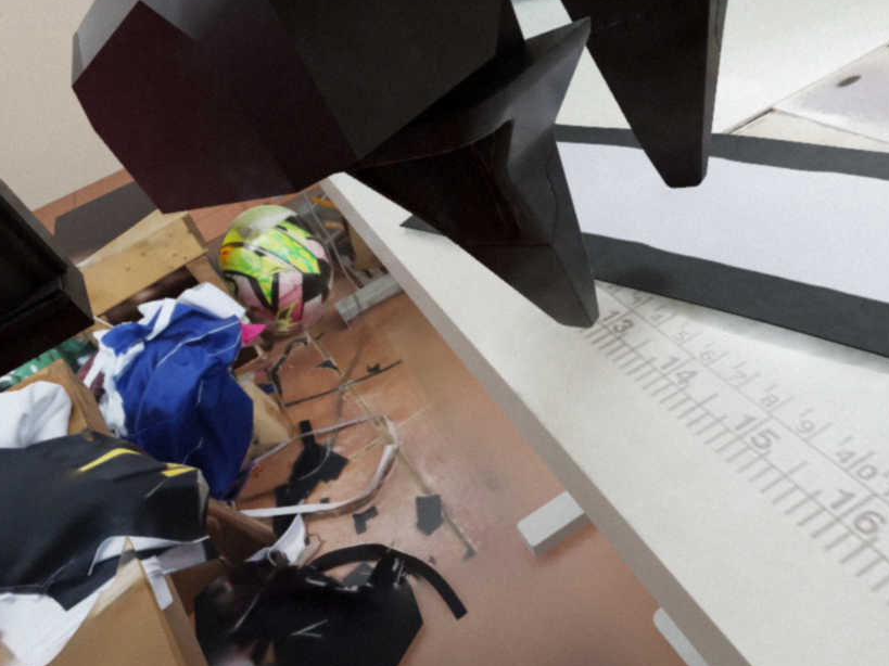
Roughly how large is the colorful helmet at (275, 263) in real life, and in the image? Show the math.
Real size ≈ 30.1 cm
Edge pixels: (237, 217), (317, 313)
Size in the image = sqrt((317 - 237)^2 + (313 - 217)^2) = 125 px
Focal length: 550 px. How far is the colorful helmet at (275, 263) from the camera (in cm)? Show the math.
Depth = focal length * real size / size in the image = 550 * 30.1 / 125 = 132.4 cm
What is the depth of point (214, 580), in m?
0.962
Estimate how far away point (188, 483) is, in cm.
57.3
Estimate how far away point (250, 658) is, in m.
0.858
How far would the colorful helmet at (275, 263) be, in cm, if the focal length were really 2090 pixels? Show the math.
Depth = focal length * real size / size in the image = 2090 * 30.1 / 125 = 503.3 cm
